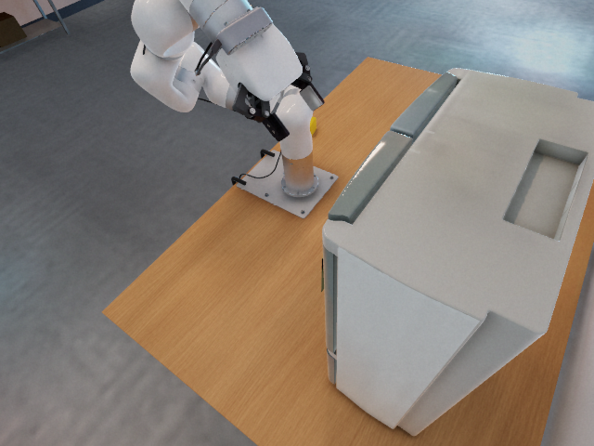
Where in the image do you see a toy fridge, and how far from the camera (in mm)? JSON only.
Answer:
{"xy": [488, 208], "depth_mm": 359}

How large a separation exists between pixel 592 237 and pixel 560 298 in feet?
0.818

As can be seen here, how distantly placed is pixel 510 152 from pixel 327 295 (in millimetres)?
280

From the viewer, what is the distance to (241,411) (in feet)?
2.562

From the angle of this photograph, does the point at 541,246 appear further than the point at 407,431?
No

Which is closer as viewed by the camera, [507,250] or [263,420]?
[507,250]

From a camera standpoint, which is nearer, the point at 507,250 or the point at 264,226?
the point at 507,250

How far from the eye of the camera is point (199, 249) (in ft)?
3.495

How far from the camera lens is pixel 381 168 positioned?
0.404m

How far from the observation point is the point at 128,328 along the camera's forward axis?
3.030 ft

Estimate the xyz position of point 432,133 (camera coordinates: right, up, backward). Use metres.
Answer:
(0.171, 0.113, -0.440)

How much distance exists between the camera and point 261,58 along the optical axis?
1.653 feet

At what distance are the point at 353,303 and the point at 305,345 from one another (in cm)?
49.0

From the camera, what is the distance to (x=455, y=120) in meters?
0.451

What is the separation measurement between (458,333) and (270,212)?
33.78 inches

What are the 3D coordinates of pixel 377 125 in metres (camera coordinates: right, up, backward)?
(0.316, 0.382, -1.368)

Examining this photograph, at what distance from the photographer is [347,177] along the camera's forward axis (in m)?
1.208

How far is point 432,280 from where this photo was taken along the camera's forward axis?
1.035ft
